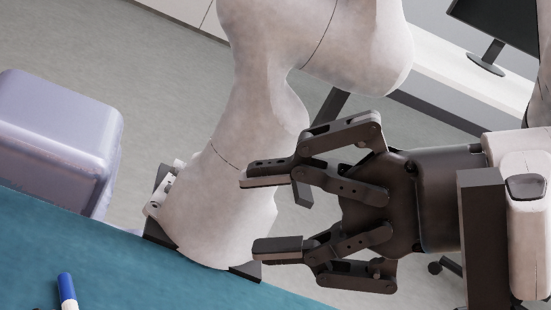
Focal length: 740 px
### Quick check: how far is the spot at pixel (260, 26) from the blue-capped marker @ (67, 309)? Answer in a sentence.
They're about 37.8 cm apart.

### Distance from camera: which is greater, the spot at pixel (7, 300) or the spot at pixel (323, 242)? Answer in a sentence.
That would be the spot at pixel (7, 300).

### What's the distance to the spot at pixel (543, 91) from the camera position? Answer in a sentence.
I'd estimate 55.2 cm.

### Camera-wise, the spot at pixel (260, 26) or the spot at pixel (21, 113), which is closer? Tell me briefly.
the spot at pixel (260, 26)

### The spot at pixel (221, 288) is further than the blue-capped marker @ (67, 309) by how much? Answer in a sentence.
I'd say 18.6 cm.

### So how far away from us is the spot at pixel (55, 307) in this picture? Answer in a sentence.
Its depth is about 78.6 cm.

### What's the as-the-crow-flies distance from the spot at pixel (323, 242) to the spot at pixel (55, 307)? Tell me briefly.
Roughly 36.6 cm.

### Report the point-to-point distance between the spot at pixel (21, 113) and the spot at pixel (7, 300). Tell me briefly.
Roughly 34.7 cm.

